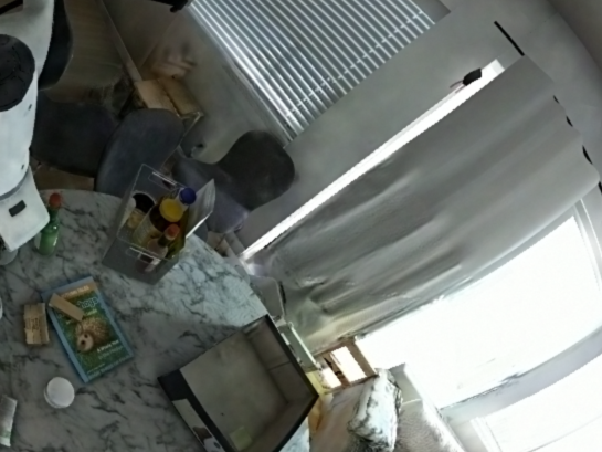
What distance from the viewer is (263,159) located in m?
1.62

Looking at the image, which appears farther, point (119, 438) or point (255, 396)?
point (255, 396)

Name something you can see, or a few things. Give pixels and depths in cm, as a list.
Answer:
- clear storage bin (117, 252): 54.5 cm
- hedgehog book (95, 329): 47.5 cm
- block (75, 312): 44.7 cm
- brown wooden furniture (150, 91): 174.5 cm
- open box (250, 381): 70.4 cm

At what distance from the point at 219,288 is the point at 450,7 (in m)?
1.72

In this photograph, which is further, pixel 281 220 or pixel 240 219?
pixel 281 220

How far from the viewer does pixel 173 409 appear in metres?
0.51

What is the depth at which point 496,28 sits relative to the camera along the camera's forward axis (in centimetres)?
106.8

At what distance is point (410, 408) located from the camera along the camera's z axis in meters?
1.40

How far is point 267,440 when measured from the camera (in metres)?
0.58

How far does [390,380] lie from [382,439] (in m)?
0.40

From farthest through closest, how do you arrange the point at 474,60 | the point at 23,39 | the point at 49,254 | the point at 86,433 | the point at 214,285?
the point at 474,60, the point at 214,285, the point at 49,254, the point at 86,433, the point at 23,39

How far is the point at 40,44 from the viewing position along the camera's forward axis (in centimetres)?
17.1

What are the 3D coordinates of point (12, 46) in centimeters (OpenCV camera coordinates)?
(-21.7, -13.3, 11.6)

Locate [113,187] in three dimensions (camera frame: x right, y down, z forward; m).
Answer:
(-0.733, -0.146, 0.992)

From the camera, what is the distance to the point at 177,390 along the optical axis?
490 mm

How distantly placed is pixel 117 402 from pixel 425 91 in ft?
5.57

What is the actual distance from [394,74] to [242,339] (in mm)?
1420

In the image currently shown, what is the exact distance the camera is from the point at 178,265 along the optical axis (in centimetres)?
74.7
